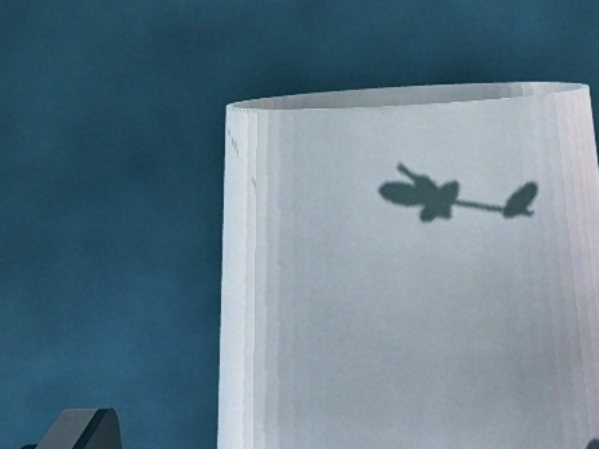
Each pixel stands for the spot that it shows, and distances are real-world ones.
Q1. need distance pixel (115, 252) to pixel (106, 70)
A1. 34mm

Q2. Seen from the camera, which is farther off, pixel (106, 70) or pixel (546, 98)?
A2. Pixel (106, 70)

Q3. How much distance separates the camera from pixel (271, 11)?
A3. 176mm

Q4. What's the distance from my viewpoint to pixel (115, 252)?
A4. 191mm

Q5. What's the depth to pixel (185, 166)?
A5. 185mm

Q6. Tell me how far into the scene pixel (52, 245) sits, measured from the camera.
A6. 191mm

Q7. Can you tell how far pixel (319, 101) is from the camera?
A7. 175mm

